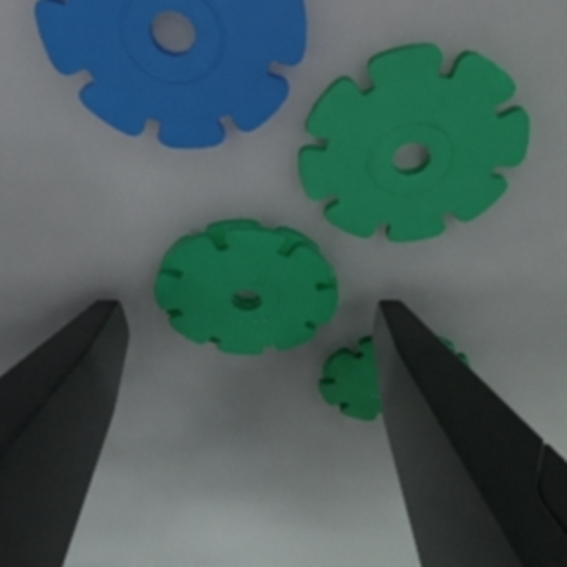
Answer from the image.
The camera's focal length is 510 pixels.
Prompt: How wide should I open the fingers to get around the green notched disc at [470, 136]?
[A] 1.2 inches [B] 2.5 inches
Response: [A] 1.2 inches

Prompt: I want to know how far the green notched disc at [470, 136] is from the camera.
[A] 1.4 inches [B] 2.9 inches [C] 5.8 inches
Response: [B] 2.9 inches

